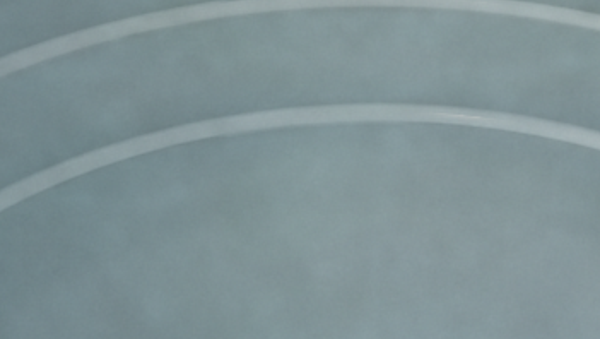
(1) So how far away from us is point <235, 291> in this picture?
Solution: 5.4 inches
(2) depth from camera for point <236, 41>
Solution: 5.0 inches
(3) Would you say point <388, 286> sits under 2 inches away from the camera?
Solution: no
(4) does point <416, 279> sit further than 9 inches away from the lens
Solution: no
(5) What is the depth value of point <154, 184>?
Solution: 5.1 inches
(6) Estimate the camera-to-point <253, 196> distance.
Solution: 5.2 inches
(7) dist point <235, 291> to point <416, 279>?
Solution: 0.7 inches
